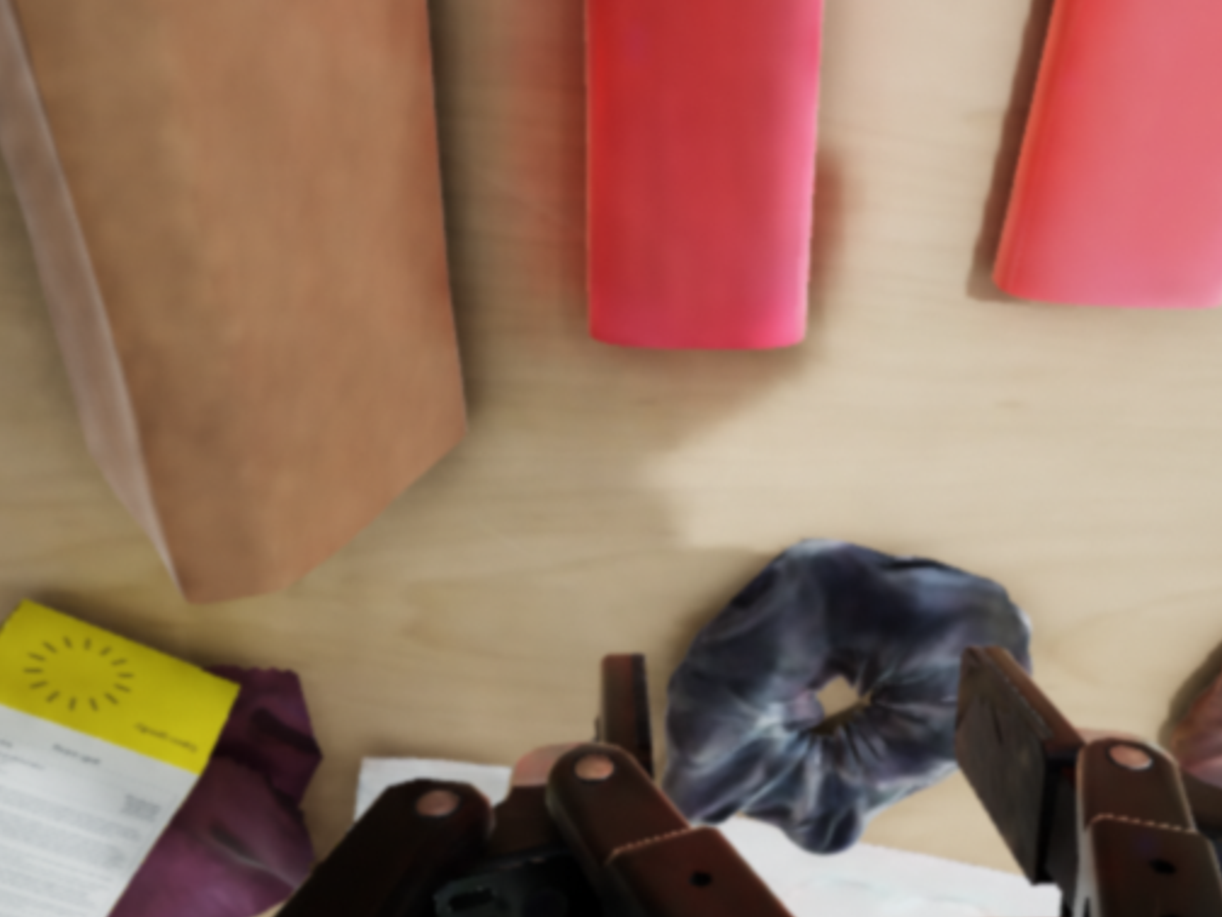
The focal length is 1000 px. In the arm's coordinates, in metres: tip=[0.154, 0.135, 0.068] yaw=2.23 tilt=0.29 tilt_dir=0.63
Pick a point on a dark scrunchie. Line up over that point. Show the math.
Dark scrunchie: at (726, 707)
Going straight down, the gripper lands at: (761, 492)
Offset right in the picture ~ -0.006 m
Offset up in the picture ~ -0.052 m
Picture right, in the arm's axes = (cos(yaw), sin(yaw)) = (cos(2.23), sin(2.23)) = (-0.612, 0.790)
Picture up, in the arm's axes = (-sin(yaw), cos(yaw)) = (-0.790, -0.612)
Move = offset right * picture right + offset up * picture up = -0.006 * (-0.612, 0.790) + (-0.052) * (-0.790, -0.612) = (0.045, 0.027) m
Goal = tip + move = (0.154, 0.135) + (0.045, 0.027) = (0.199, 0.162) m
Distance to move = sqrt(0.045**2 + 0.027**2) = 0.052 m
Lined up before the move (within 0.02 m)? 0.052 >= 0.02, so no
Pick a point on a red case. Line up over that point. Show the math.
Red case: at (733, 95)
Going straight down, the gripper lands at: (761, 492)
Offset right in the picture ~ -0.012 m
Offset up in the picture ~ 0.088 m
Picture right, in the arm's axes = (cos(yaw), sin(yaw)) = (cos(2.23), sin(2.23)) = (-0.612, 0.790)
Picture up, in the arm's axes = (-sin(yaw), cos(yaw)) = (-0.790, -0.612)
Move = offset right * picture right + offset up * picture up = -0.012 * (-0.612, 0.790) + 0.088 * (-0.790, -0.612) = (-0.062, -0.063) m
Goal = tip + move = (0.154, 0.135) + (-0.062, -0.063) = (0.092, 0.072) m
Distance to move = sqrt((-0.062)**2 + (-0.063)**2) = 0.088 m
Lined up before the move (within 0.02 m)? 0.088 >= 0.02, so no
